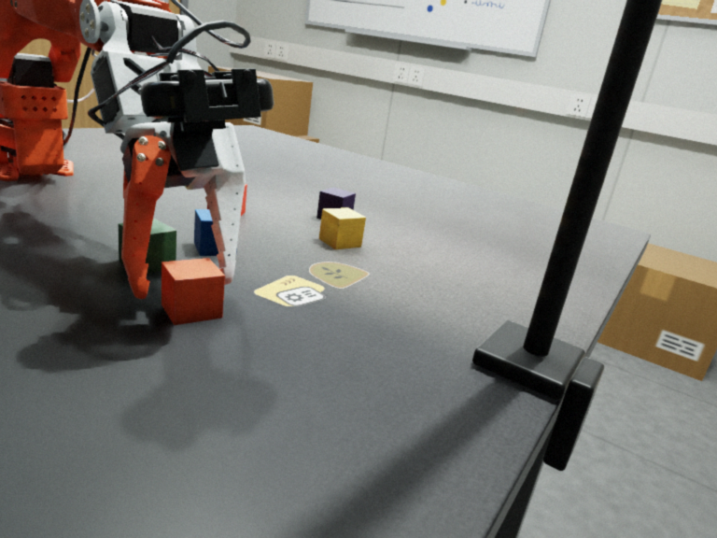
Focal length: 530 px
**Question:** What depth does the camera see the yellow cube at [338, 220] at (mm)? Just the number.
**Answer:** 470

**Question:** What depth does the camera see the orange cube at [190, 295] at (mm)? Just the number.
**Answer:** 316

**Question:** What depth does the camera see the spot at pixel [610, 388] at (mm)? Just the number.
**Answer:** 1763

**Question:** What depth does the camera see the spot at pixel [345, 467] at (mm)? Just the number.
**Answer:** 230

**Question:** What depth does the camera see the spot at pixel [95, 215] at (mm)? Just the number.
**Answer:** 472

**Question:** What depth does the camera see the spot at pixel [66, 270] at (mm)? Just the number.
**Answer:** 365

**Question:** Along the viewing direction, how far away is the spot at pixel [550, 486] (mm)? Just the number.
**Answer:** 1288

